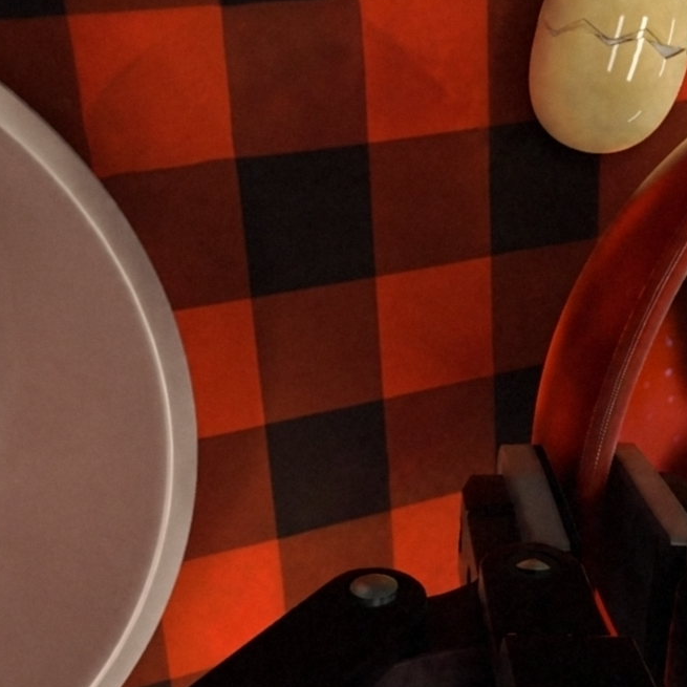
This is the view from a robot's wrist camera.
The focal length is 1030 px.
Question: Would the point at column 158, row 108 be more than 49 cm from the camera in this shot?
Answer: No.

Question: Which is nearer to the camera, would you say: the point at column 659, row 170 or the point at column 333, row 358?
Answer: The point at column 659, row 170.

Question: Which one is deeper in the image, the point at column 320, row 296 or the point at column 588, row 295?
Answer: The point at column 320, row 296.

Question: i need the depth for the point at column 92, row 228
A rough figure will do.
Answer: About 21 cm.

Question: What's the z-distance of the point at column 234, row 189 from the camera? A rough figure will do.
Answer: About 30 cm.

